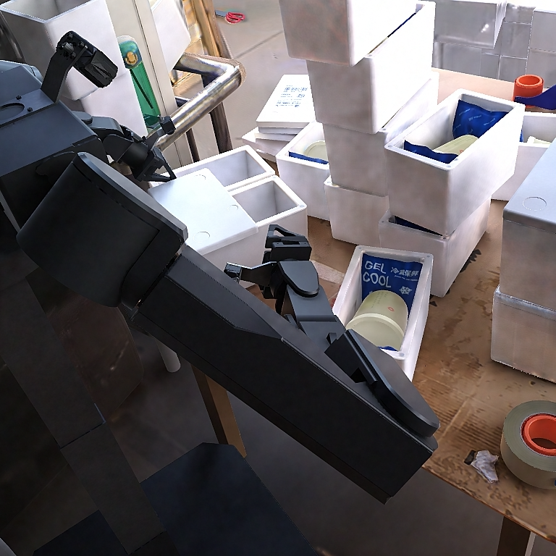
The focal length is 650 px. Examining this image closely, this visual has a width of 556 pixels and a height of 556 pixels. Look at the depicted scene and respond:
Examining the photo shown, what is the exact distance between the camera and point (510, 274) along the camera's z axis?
1033 mm

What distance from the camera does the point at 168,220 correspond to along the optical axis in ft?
2.03

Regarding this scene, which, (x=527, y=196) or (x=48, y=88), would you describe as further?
(x=527, y=196)

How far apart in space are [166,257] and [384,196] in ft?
2.65

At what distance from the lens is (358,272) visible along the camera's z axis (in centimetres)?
121.8

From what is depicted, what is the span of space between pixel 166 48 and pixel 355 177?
86.7cm

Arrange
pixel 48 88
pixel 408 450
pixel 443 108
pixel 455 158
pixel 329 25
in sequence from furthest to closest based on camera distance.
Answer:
pixel 443 108
pixel 455 158
pixel 329 25
pixel 48 88
pixel 408 450

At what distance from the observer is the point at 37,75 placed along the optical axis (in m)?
0.91

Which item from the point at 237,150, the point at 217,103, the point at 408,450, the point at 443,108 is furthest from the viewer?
the point at 217,103

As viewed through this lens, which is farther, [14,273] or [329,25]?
[329,25]

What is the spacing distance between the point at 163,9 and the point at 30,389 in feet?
4.44

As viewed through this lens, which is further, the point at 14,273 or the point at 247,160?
the point at 247,160

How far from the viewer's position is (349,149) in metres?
1.31

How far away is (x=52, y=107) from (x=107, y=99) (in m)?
0.86

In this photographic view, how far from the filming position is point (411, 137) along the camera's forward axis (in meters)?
1.23

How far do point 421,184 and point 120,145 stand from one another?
0.60 meters

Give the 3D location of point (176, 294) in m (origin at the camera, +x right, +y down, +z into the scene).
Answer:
(-0.096, 0.015, 0.618)

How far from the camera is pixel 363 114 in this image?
1.21 m

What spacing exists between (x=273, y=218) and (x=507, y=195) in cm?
57.3

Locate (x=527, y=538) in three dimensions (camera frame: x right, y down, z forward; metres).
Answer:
(0.443, 0.463, 1.160)

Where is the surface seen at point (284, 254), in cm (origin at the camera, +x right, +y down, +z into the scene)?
(1.0, -3.7, 101.6)

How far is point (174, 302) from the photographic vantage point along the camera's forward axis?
61.9 centimetres

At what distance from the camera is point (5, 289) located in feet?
2.54
